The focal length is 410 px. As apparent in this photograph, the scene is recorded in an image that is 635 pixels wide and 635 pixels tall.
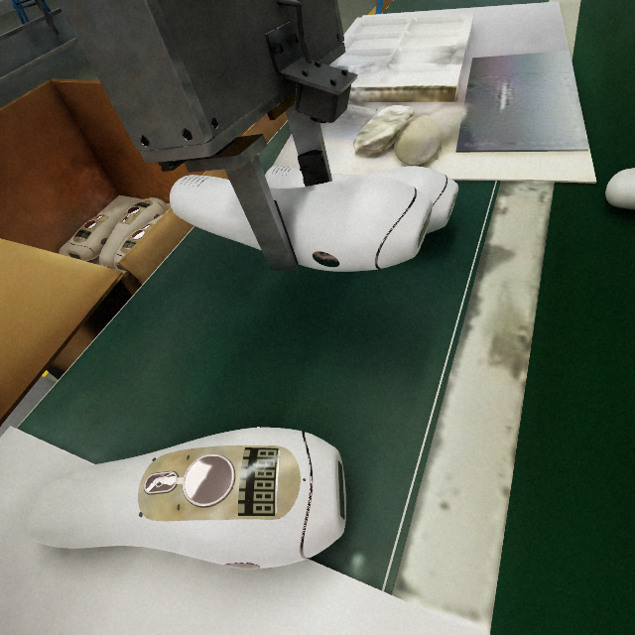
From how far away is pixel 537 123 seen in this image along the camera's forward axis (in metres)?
0.487

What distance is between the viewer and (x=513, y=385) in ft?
0.949

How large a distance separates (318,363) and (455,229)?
0.195 metres

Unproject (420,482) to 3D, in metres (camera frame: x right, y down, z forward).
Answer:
(0.064, 0.103, 0.258)

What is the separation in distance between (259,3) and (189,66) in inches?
2.56

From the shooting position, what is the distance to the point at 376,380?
307 mm

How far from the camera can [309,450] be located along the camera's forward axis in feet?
0.764

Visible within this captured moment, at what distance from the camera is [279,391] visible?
1.025 ft

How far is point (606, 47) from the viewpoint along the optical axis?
60.1cm

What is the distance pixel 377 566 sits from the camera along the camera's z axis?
233 millimetres

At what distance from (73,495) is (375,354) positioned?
217 millimetres

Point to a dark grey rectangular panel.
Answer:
[522,97]

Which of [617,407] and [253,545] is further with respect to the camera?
[617,407]

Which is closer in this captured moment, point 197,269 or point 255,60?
point 255,60

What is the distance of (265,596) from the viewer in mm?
229

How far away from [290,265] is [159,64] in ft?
0.442

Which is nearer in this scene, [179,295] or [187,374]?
[187,374]

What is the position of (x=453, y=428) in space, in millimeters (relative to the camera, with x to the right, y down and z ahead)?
(91, 74, 276)
